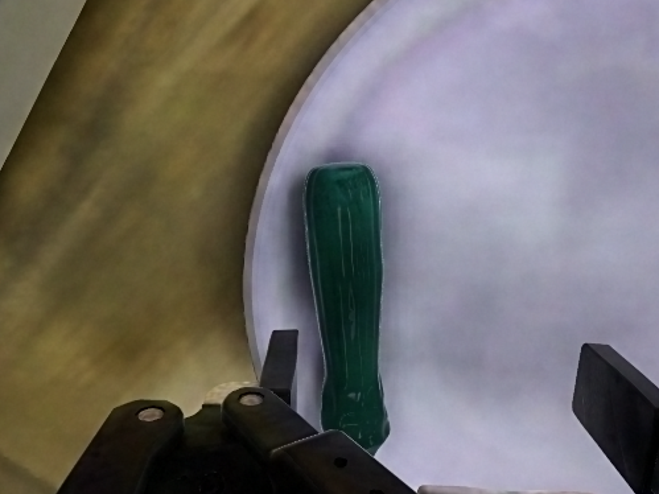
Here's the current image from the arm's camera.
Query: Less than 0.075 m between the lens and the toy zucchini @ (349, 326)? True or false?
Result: false
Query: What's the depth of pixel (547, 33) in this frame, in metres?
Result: 0.184 m
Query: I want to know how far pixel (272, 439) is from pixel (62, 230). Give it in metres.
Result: 0.145 m
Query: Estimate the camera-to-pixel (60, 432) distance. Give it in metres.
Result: 0.227 m
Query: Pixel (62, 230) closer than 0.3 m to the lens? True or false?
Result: true
